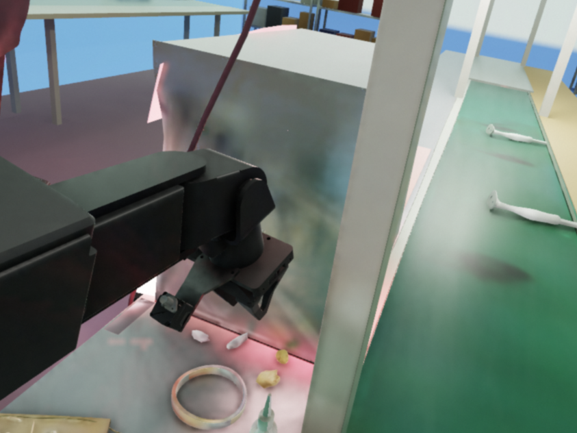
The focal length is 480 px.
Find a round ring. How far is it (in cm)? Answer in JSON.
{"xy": [226, 421], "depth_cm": 53.5}
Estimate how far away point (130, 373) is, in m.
0.585
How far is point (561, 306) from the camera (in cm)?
88.2
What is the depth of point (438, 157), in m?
1.563
